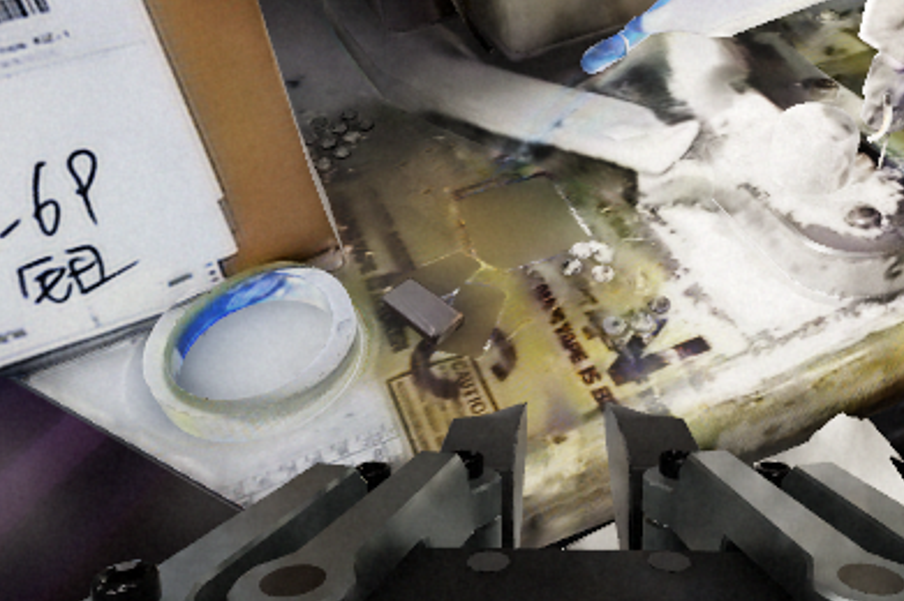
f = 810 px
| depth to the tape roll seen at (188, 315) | 36.4 centimeters |
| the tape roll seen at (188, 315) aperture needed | 8.5 centimeters |
